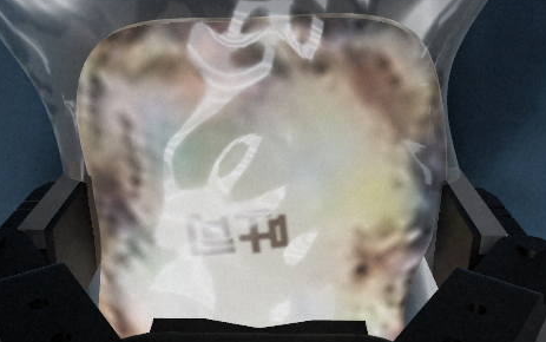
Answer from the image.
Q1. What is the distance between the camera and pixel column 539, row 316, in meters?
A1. 0.090 m from the camera.

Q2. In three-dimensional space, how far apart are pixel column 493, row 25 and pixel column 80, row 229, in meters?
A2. About 0.106 m, straight-line.

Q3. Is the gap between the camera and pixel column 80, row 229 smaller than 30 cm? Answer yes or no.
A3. Yes

